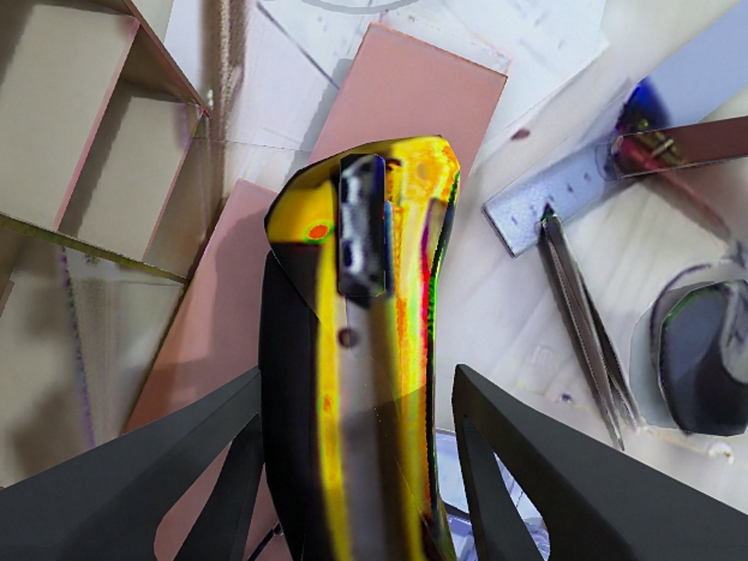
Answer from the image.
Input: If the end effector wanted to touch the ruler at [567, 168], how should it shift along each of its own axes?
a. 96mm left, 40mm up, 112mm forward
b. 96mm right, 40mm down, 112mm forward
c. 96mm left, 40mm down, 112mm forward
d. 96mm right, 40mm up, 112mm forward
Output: d.
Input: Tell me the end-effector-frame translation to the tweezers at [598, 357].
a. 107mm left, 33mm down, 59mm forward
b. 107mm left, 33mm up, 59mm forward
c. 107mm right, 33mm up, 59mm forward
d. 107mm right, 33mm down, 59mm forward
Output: d.
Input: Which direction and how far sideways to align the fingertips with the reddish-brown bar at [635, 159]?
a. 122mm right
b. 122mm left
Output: a.
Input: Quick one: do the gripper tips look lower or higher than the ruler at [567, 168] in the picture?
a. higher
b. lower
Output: b.
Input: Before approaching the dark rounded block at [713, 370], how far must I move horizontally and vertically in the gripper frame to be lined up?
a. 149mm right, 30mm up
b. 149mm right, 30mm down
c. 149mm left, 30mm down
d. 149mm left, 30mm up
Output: b.
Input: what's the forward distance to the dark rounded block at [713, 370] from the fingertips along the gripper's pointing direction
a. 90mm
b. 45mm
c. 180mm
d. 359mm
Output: b.
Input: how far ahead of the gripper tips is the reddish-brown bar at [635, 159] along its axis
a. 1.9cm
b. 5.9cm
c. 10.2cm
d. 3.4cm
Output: c.
